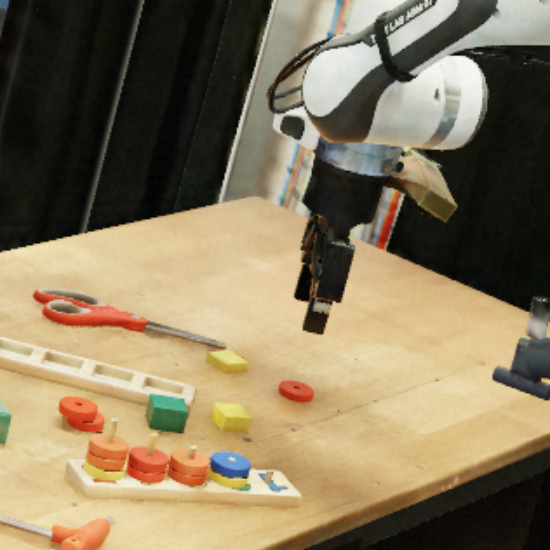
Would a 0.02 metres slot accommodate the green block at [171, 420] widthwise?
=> Nope.
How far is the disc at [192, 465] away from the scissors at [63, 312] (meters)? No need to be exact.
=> 0.4 metres.
